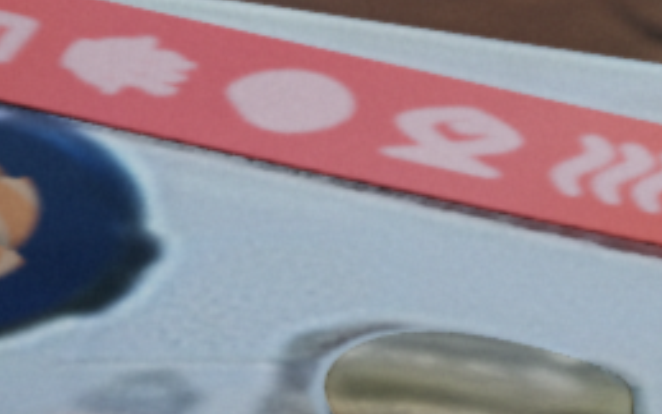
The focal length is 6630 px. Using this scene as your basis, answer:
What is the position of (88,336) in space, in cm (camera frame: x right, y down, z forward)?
(-2.8, 1.5, 75.3)

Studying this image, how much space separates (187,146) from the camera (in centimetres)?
78.7

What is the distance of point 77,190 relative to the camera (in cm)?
77.8

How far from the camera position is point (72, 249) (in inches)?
30.21

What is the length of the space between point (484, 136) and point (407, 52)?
0.075ft

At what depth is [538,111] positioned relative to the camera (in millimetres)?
795

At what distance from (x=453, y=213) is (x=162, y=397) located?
0.052 meters

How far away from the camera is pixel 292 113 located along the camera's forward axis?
792 millimetres

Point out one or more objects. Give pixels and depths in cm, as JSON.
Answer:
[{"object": "red chopstick sleeve", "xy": [576, 167], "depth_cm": 78.4}]

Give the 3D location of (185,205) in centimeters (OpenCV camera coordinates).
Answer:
(-1.7, 0.0, 77.6)

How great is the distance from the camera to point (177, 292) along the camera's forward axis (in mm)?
761

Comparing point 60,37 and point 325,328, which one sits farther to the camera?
point 60,37

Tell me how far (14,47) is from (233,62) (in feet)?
0.088

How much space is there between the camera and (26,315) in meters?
0.756

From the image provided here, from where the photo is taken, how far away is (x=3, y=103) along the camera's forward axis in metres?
0.793

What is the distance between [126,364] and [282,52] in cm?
6.9
